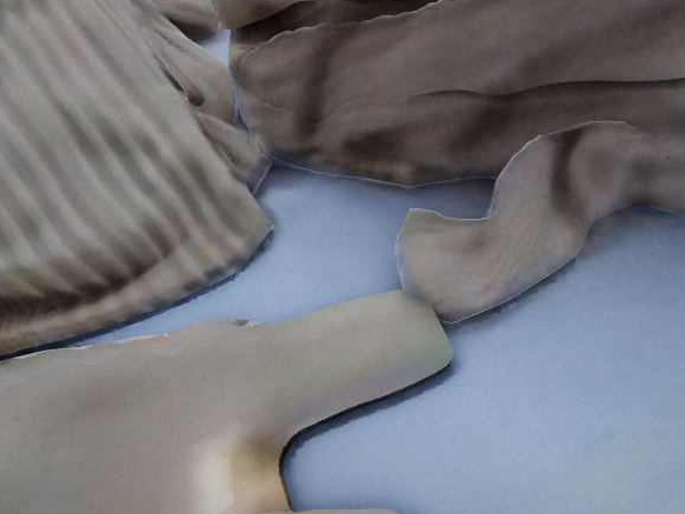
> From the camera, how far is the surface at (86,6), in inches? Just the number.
10.9
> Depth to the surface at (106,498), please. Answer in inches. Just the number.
5.7
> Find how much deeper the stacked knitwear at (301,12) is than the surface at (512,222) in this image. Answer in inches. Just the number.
2.8
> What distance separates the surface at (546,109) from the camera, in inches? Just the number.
8.0
